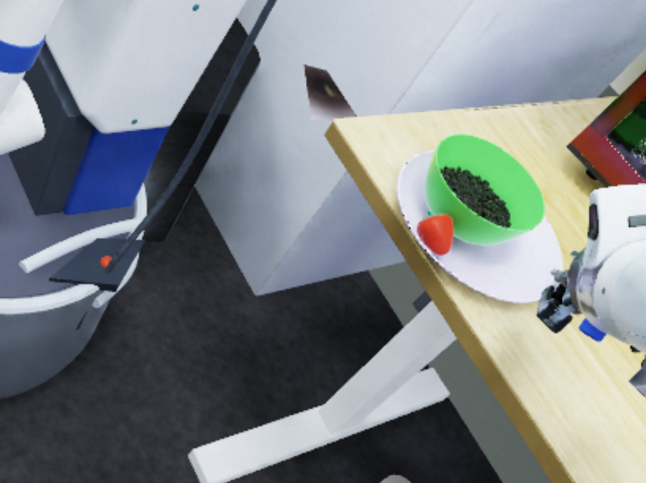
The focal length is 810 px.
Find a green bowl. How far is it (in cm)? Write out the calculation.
Location: (485, 234)
Edge pixels: (436, 149), (521, 235)
Apparent size = √((521 − 436)² + (235 − 149)²) = 121 px
True size ≈ 15.5 cm
Depth = focal length × true size ÷ apparent size = 810 × 15.5 ÷ 121 = 103.8 cm
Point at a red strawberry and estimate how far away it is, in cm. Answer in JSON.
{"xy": [441, 240], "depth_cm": 96.8}
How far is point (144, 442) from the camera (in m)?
1.610
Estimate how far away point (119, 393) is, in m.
1.654
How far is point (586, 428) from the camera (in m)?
0.922
